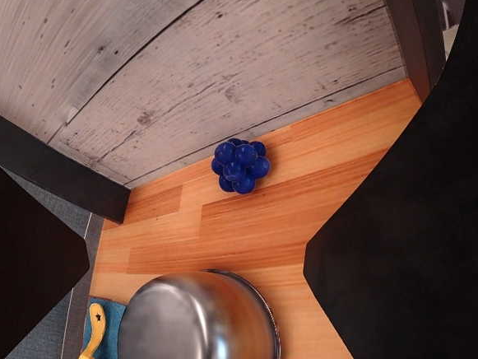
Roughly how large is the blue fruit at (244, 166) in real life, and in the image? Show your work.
True span ~ 4.5 cm
Opposite edges: (211, 162), (269, 170)
Apparent span = sqrt((269 - 211)**2 + (170 - 162)**2) = 59 px
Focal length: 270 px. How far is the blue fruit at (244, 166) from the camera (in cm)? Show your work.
Distance = focal length * true span / apparent span = 270 * 4.5 / 59 = 20.6 cm
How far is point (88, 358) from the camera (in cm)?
19.2
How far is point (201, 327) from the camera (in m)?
0.12
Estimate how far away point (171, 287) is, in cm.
14.5
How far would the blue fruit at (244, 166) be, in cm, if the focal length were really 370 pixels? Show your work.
Distance = focal length * true span / apparent span = 370 * 4.5 / 59 = 28.2 cm
